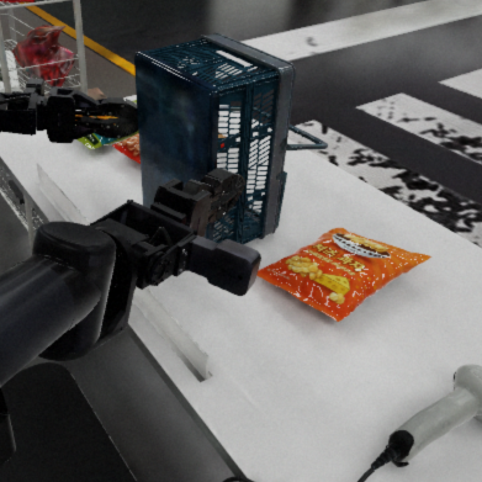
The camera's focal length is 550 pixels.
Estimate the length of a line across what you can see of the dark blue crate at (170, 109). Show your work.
Physical size: about 30.0 cm
Opposite edges: (139, 143), (309, 133)
Apparent size = sqrt((309 - 139)^2 + (143 - 133)^2) = 170 px
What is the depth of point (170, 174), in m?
0.891
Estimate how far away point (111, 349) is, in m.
1.767
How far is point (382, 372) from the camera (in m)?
0.724
